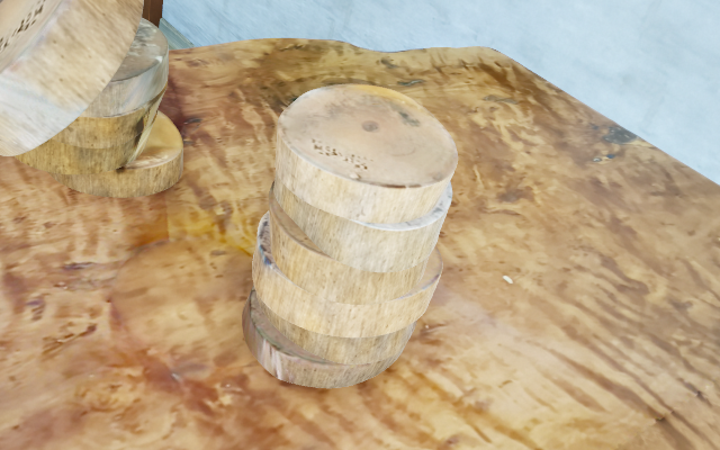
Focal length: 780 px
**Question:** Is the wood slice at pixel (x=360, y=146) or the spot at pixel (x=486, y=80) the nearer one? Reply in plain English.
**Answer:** The closer one is the wood slice at pixel (x=360, y=146).

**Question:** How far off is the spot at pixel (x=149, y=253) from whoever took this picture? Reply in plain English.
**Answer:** I'd estimate 38.7 centimeters.

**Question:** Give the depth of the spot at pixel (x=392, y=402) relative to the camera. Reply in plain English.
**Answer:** Its depth is about 34.7 centimeters.

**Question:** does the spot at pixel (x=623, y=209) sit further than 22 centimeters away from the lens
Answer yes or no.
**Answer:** yes

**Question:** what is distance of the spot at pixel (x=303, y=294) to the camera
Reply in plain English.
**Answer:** Close to 31.1 centimeters.

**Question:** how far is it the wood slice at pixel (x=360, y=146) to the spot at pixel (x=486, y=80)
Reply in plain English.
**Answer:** Just about 35.2 centimeters.

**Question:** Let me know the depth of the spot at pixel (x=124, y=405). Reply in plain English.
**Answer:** 31.6 centimeters from the camera.

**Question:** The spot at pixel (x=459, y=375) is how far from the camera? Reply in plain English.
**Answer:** 36.8 centimeters or so.

